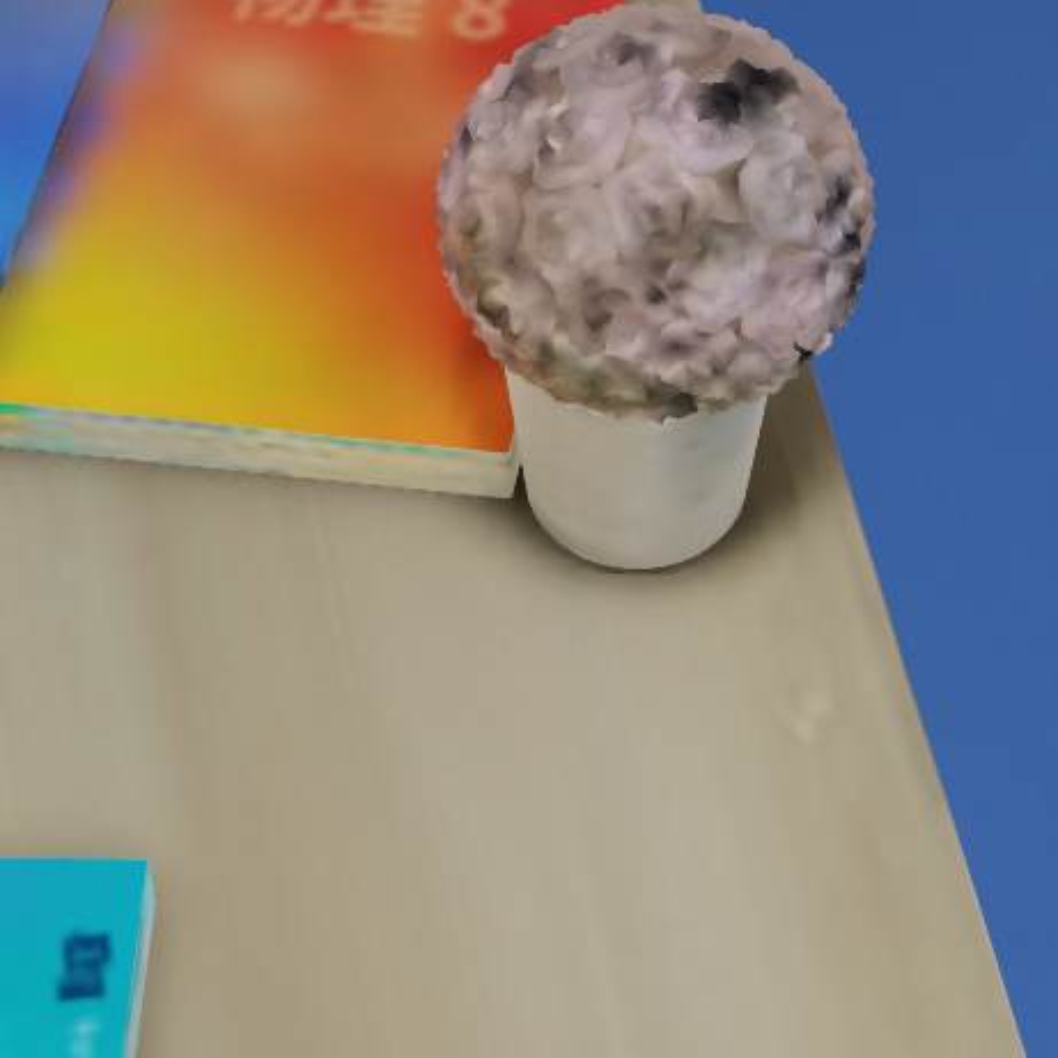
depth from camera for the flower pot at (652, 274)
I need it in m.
Close to 1.22 m.
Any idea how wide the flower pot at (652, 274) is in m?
Around 0.11 m, I'd say.
